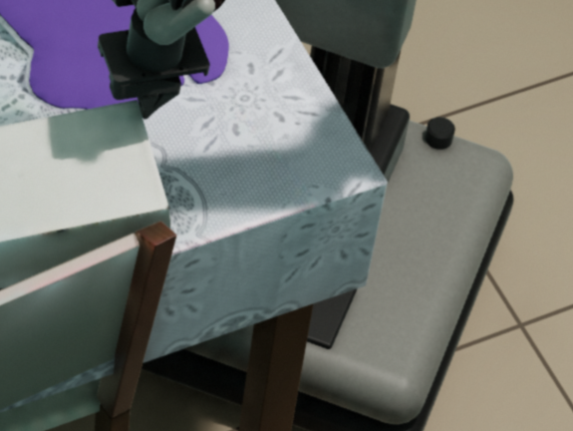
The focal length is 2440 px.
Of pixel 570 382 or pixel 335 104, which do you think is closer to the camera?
pixel 335 104

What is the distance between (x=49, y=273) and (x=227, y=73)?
42.4cm

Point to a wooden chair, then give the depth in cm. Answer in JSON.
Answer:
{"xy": [63, 311], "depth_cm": 251.3}

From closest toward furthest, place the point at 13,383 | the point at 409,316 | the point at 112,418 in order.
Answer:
the point at 13,383 < the point at 112,418 < the point at 409,316

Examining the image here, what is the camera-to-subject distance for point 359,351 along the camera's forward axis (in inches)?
127.49

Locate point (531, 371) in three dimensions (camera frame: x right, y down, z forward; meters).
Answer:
(0.349, 0.222, 3.472)

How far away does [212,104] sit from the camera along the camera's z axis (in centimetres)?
273.0

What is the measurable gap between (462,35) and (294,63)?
1103mm

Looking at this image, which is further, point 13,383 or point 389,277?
point 389,277

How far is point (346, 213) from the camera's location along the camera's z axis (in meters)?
2.697

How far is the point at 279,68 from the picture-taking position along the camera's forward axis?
2.771 metres

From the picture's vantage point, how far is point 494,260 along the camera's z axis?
3583 millimetres

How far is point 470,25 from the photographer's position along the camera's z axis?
3.855 metres

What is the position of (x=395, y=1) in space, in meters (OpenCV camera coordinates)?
(0.128, -0.252, 2.874)

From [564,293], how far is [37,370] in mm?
1161

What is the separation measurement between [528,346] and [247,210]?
3.135 ft

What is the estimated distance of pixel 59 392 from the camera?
2.832 metres

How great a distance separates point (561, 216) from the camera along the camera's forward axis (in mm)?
3643
